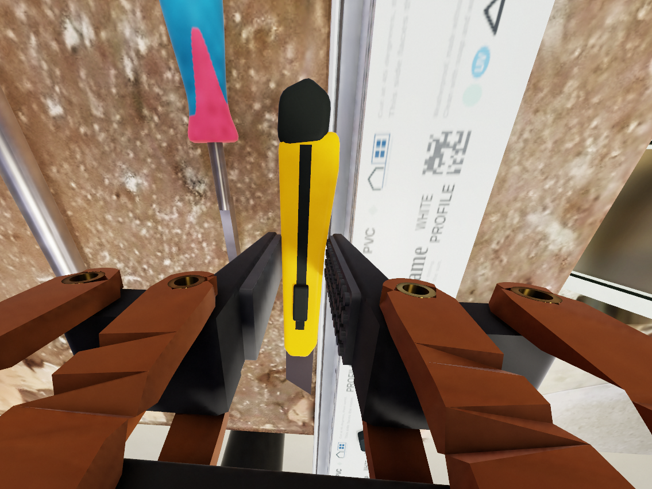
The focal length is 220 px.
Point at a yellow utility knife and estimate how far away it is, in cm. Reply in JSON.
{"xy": [304, 115], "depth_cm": 8.4}
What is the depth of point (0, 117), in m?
0.132
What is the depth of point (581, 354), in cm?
2.5
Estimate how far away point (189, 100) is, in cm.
12.0
